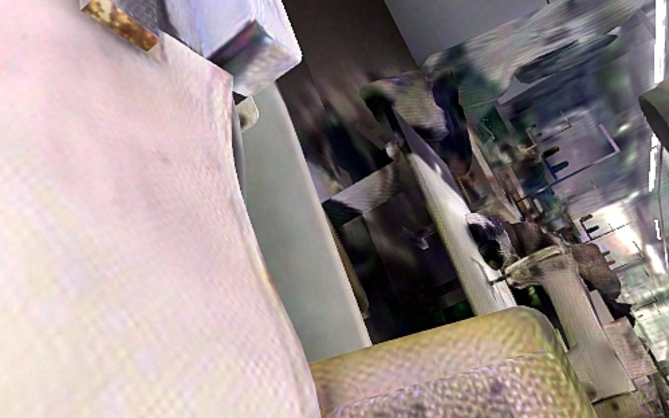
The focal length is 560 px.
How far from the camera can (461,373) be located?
14.2cm

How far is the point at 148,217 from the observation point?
11.8cm

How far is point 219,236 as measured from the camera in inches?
5.24

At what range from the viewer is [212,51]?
0.609 feet

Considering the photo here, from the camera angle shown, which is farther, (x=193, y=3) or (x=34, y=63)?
(x=193, y=3)

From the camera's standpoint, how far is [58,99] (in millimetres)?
118

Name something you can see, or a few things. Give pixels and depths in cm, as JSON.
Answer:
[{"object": "grey block", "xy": [126, 12], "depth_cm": 14.6}, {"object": "white box", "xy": [248, 2], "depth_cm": 18.4}]

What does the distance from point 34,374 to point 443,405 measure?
0.309 ft

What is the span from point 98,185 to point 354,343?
0.752 metres

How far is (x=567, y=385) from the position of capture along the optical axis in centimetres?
13.9

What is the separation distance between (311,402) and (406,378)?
3.4 centimetres

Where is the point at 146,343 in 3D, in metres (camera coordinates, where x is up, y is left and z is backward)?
(-0.024, 0.034, -0.099)

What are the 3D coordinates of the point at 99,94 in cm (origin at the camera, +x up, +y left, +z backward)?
(2.7, 5.6, -12.8)

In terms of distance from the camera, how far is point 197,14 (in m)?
0.196

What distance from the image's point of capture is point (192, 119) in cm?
15.5

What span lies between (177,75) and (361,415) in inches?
4.20
